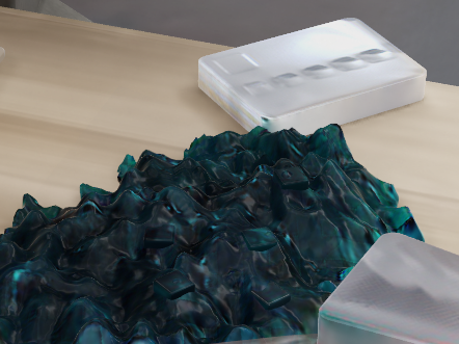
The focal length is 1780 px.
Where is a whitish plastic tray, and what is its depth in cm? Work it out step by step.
Pixel: (306, 83)
Opposite edges: (219, 105), (405, 55)
Size in pixels = √((405 − 219)² + (105 − 55)²) = 193 px
Physical size ≈ 15.9 cm
Depth = focal length × physical size ÷ size in pixels = 1780 × 15.9 ÷ 193 = 146.6 cm
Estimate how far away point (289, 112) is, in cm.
135.2
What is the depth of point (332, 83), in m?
1.390
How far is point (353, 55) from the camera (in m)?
1.427
